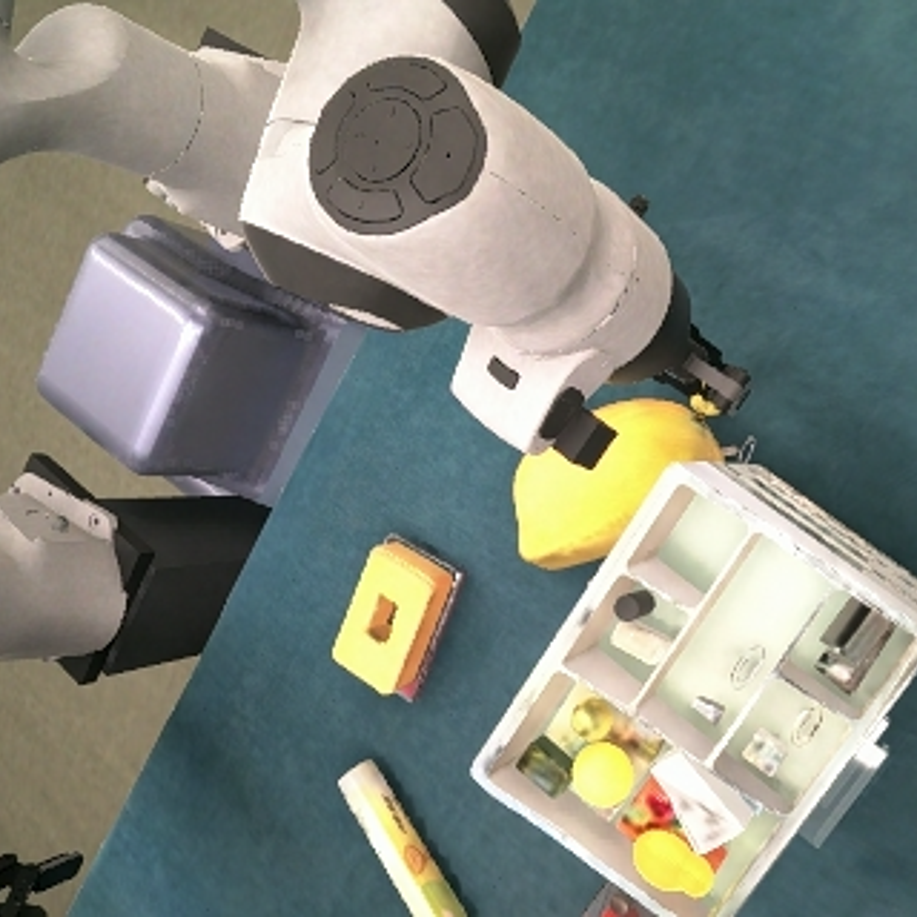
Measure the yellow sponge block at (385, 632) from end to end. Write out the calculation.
Physical size ~ 11.9 cm
Opposite edges: (366, 682), (418, 553)
Apparent size = sqrt((418 - 366)**2 + (682 - 553)**2) = 139 px
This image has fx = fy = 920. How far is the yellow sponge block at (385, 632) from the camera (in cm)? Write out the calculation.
Distance = focal length * physical size / apparent size = 920 * 11.9 / 139 = 78.8 cm
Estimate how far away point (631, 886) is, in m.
0.498
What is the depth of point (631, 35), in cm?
74.3
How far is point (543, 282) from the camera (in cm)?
37.4
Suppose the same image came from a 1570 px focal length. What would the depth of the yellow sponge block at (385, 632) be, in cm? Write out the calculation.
Distance = focal length * physical size / apparent size = 1570 * 11.9 / 139 = 134.4 cm
